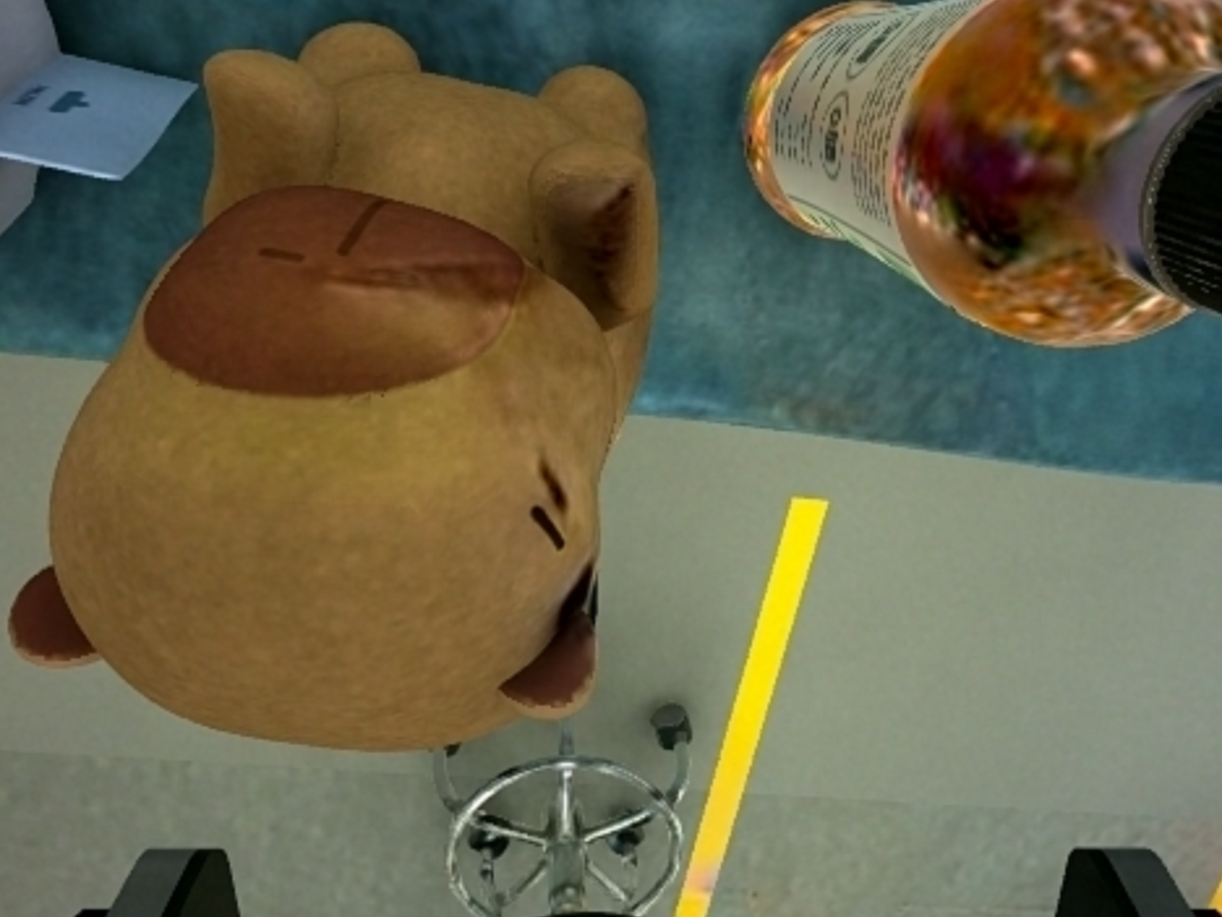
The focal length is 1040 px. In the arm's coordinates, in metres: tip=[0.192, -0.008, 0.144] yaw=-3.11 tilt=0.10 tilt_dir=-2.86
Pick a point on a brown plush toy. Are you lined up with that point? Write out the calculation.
Brown plush toy: at (369, 406)
Where the gripper would land: (593, 510)
Gap right in the image ≈ -0.034 m
Gap up in the image ≈ 0.032 m
Image right, in the arm's axes = (cos(yaw), sin(yaw)) = (cos(-3.11), sin(-3.11)) = (-1.000, -0.032)
Image up, in the arm's axes = (-sin(yaw), cos(yaw)) = (0.032, -1.000)
Move = gap right · image right + gap up · image up = -0.034 · (-1.000, -0.032) + 0.032 · (0.032, -1.000) = (0.035, -0.031) m
Target = tip + move = (0.192, -0.008) + (0.035, -0.031) = (0.227, -0.039) m
Length of the move = √(0.035² + (-0.031)²) = 0.047 m
Lined up (within 0.02 m)? 0.047 ≥ 0.02, so no
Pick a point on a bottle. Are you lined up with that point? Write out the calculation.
Bottle: at (996, 163)
Where the gripper would land: (593, 510)
Gap right in the image ≈ 0.060 m
Gap up in the image ≈ 0.064 m
Image right, in the arm's axes = (cos(yaw), sin(yaw)) = (cos(-3.11), sin(-3.11)) = (-1.000, -0.032)
Image up, in the arm's axes = (-sin(yaw), cos(yaw)) = (0.032, -1.000)
Move = gap right · image right + gap up · image up = 0.060 · (-1.000, -0.032) + 0.064 · (0.032, -1.000) = (-0.058, -0.066) m
Target = tip + move = (0.192, -0.008) + (-0.058, -0.066) = (0.134, -0.074) m
Length of the move = √((-0.058)² + (-0.066)²) = 0.088 m
Lined up (within 0.02 m)? 0.088 ≥ 0.02, so no
